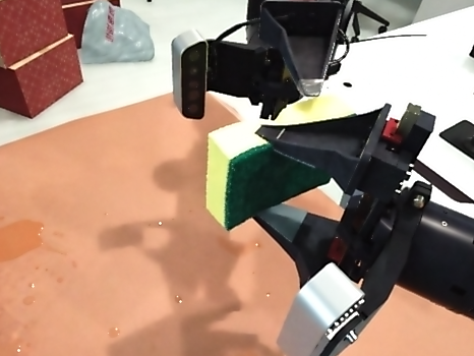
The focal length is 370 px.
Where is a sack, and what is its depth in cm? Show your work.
Location: (125, 44)
Edges: (83, 31), (149, 31)
Span in pixels = 149 - 83 = 66 px
True span ≈ 34.7 cm
Depth = focal length * true span / span in pixels = 370 * 34.7 / 66 = 194.5 cm
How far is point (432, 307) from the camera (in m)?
0.442
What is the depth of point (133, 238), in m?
0.451
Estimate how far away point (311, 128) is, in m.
0.234
